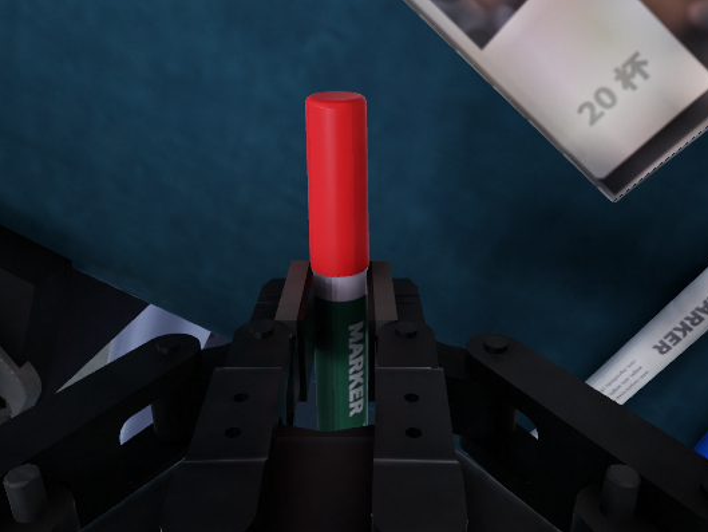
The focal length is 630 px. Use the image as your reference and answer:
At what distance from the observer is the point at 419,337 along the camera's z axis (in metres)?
0.132

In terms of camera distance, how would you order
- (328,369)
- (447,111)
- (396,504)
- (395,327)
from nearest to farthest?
(396,504)
(395,327)
(328,369)
(447,111)

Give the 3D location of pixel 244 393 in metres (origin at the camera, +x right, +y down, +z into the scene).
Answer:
(-0.018, 0.021, 0.106)

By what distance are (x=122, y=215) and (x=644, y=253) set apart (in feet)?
0.660

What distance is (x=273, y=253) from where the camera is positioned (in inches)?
9.85

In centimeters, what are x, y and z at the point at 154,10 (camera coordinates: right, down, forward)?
(-6.9, -8.9, 21.9)

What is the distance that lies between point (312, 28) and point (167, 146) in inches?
2.89

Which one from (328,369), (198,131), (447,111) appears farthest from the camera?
(198,131)

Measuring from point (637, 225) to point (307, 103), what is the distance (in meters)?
0.128

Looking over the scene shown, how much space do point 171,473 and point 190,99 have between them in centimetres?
16.5

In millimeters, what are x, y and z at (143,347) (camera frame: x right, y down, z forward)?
(-43, 17, 129)

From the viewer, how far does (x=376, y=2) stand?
0.660 ft

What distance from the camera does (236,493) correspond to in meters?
0.081

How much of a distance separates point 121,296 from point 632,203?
0.313 meters

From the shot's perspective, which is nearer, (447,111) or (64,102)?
(447,111)

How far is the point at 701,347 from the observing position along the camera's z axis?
0.226m

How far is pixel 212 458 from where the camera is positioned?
0.298 feet

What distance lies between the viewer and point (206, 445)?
0.308 ft

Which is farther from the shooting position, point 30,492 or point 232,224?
point 232,224

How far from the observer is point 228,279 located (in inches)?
10.26

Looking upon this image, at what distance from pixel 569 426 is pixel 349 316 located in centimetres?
7.2

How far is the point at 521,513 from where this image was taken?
0.089 meters

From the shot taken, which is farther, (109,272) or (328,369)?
(109,272)
